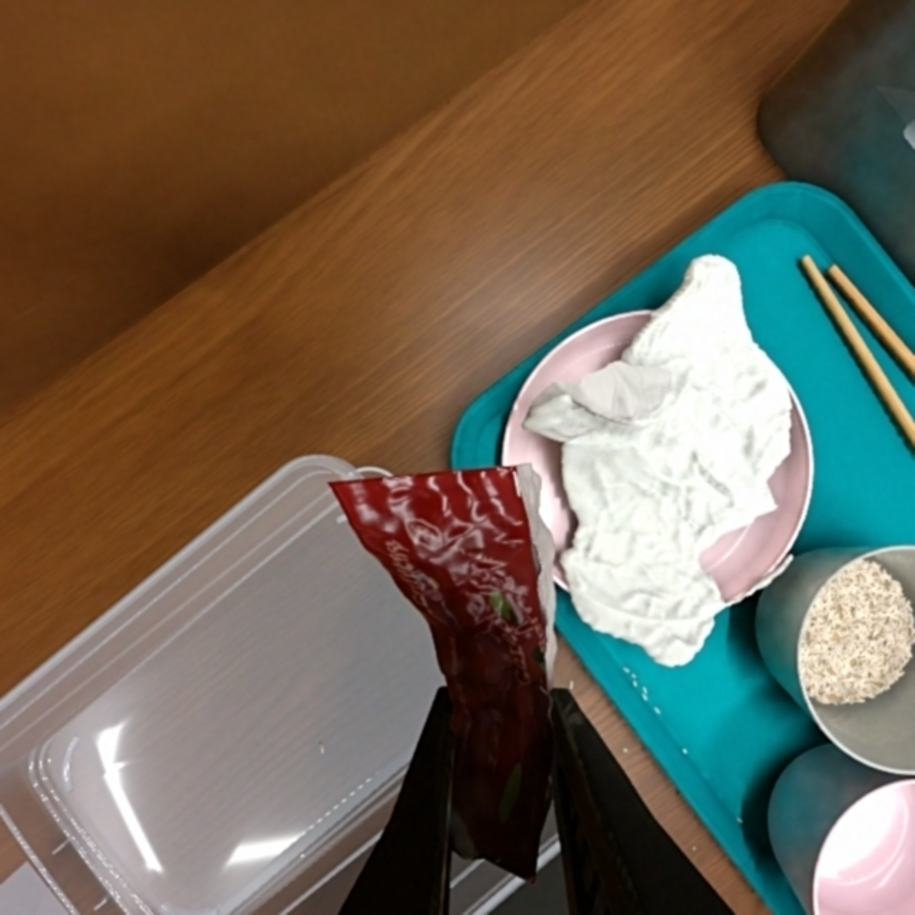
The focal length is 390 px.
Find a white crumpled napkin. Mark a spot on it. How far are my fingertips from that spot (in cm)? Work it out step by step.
Where the fingertips would meet: pixel (494, 703), depth ~ 9.7 cm
White crumpled napkin: pixel (702, 389), depth ~ 22.0 cm
Ahead = object depth - fingertip depth = 22.0 - 9.7 = 12.3 cm
Right of the fingertips ~ 12.9 cm
Down from the fingertips ~ -9.9 cm
Total distance = sqrt(ahead**2 + right**2 + down**2) = sqrt(12.3**2 + 12.9**2 + (-9.9)**2) = 20.4 cm
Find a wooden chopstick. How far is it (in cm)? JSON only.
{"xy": [861, 302], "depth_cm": 25.4}
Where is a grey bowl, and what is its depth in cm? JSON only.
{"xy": [868, 739], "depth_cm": 22.2}
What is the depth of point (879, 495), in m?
0.258
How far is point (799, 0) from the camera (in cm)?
27.1
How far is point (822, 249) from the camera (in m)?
0.261
